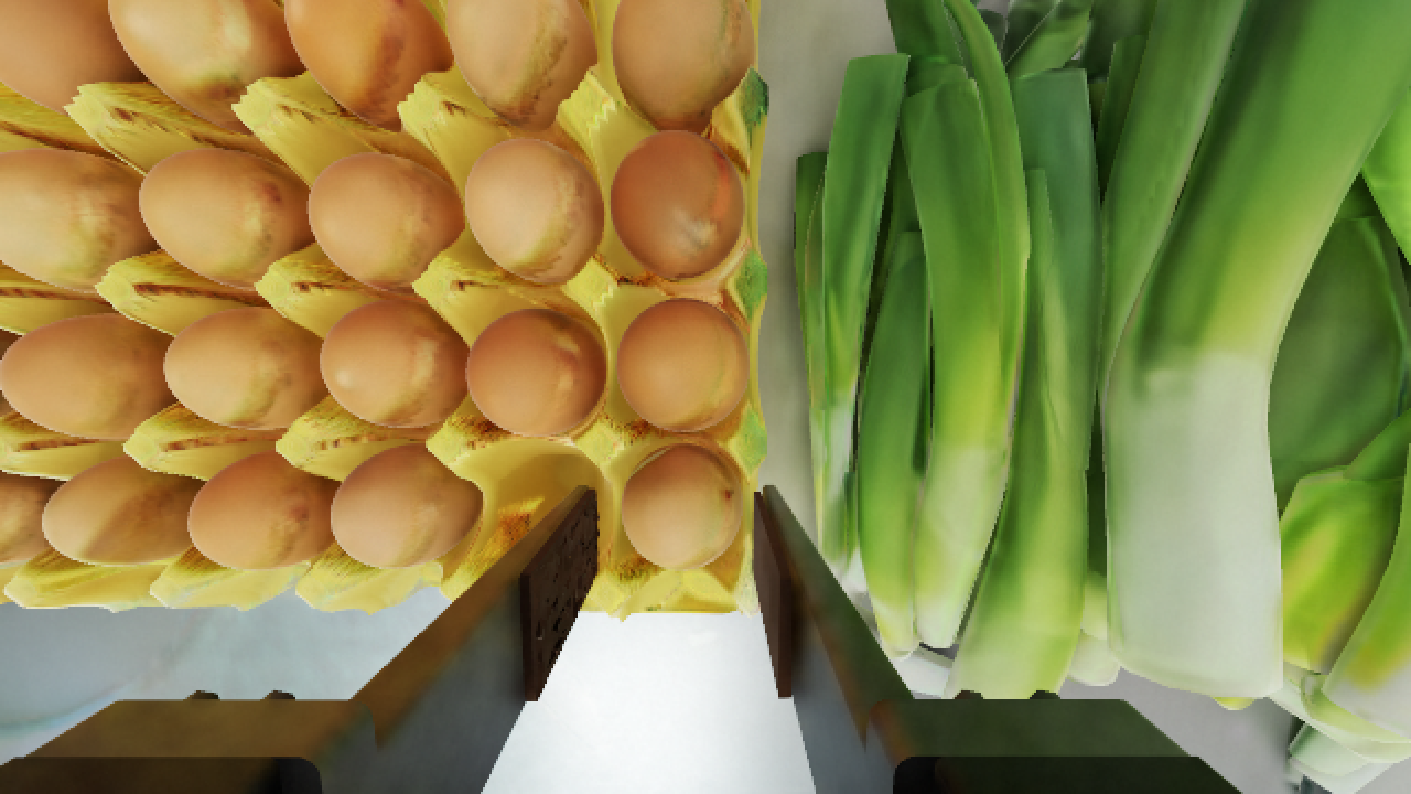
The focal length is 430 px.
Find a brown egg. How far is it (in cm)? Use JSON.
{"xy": [664, 503], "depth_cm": 13.4}
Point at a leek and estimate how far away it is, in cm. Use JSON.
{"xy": [971, 298], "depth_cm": 13.8}
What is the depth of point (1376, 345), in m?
0.121
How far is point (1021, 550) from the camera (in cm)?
13.3
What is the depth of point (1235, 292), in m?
0.101
